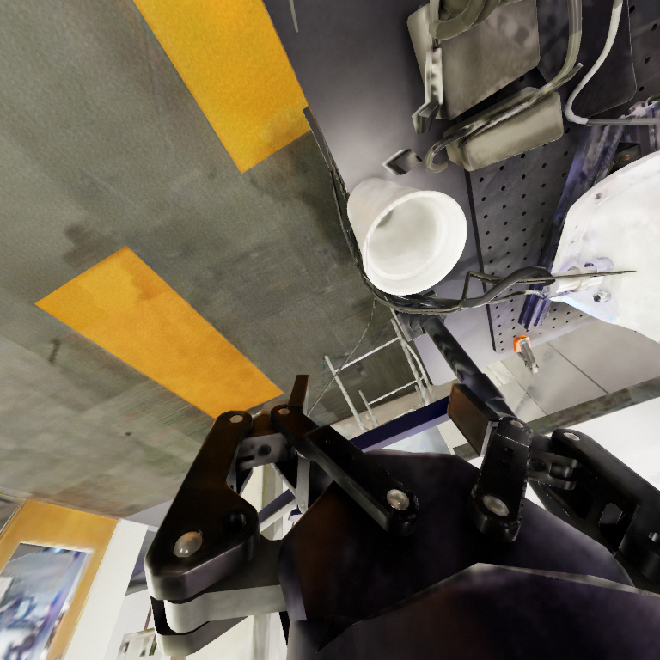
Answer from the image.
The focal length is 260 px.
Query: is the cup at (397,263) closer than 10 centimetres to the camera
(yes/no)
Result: no
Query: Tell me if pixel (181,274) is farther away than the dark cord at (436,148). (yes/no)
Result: yes
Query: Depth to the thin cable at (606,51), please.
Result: That's 22.4 centimetres.
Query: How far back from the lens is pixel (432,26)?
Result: About 21.0 centimetres.
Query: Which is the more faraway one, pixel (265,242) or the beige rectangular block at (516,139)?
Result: Pixel (265,242), it's more distant.
